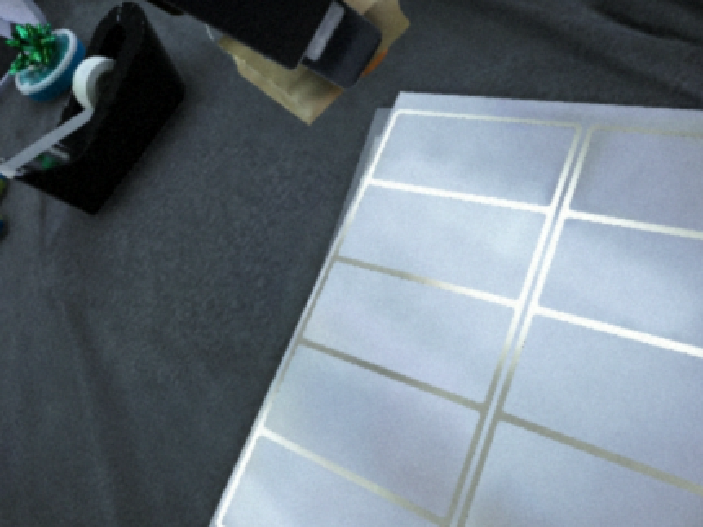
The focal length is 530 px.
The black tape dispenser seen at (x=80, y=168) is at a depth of 14.4 in.
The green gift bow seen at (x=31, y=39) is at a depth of 18.3 in.
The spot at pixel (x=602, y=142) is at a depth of 10.8 in.
